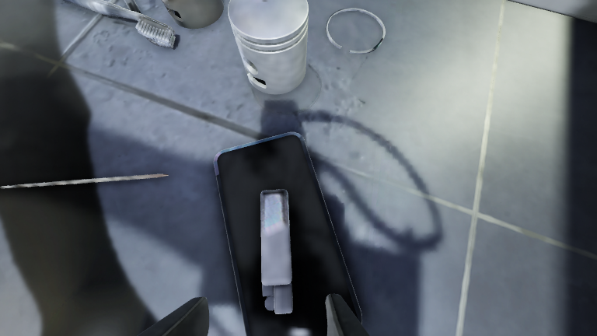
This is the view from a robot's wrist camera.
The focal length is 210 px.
Of the grey toothbrush at (167, 37) and the grey metal piston at (277, 37), the one nearer the lens is the grey metal piston.
A straight line from the grey metal piston at (277, 37) to the grey toothbrush at (167, 37) would be 132 millimeters long.
The distance from the camera to the point at (424, 324) is 144 millimeters.
Looking through the camera, the point at (296, 309) is about 136 millimeters away.
The distance from the camera to the point at (579, 68) minus the distance to the point at (12, 170) comes out to 34 millimeters.
